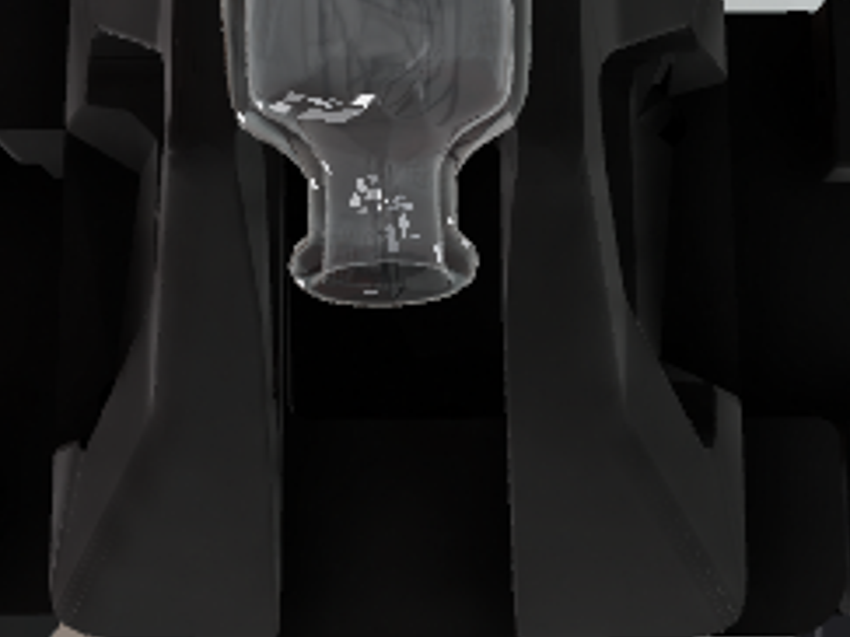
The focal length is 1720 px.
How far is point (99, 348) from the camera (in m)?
0.158
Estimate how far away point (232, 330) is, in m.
0.104
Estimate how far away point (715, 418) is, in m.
0.145
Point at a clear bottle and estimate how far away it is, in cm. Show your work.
Pixel: (414, 57)
Edges: (227, 68), (527, 68)
Size in pixels = 527 − 227 = 300 px
True size ≈ 1.5 cm
Depth = focal length × true size / size in pixels = 1720 × 1.5 / 300 = 8.6 cm
